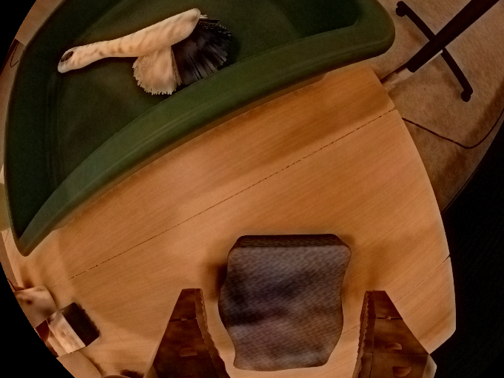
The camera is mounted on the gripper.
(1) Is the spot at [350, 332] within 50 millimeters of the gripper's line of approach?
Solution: no
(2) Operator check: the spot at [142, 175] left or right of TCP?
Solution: left
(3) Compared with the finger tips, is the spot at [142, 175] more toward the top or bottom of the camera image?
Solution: top
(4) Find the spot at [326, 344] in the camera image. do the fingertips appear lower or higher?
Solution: higher
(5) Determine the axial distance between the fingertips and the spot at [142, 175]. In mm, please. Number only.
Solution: 9
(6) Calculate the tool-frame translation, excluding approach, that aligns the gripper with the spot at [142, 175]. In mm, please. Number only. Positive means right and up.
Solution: [-109, 91]
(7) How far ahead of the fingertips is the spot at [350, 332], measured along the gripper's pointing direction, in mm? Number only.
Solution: 10
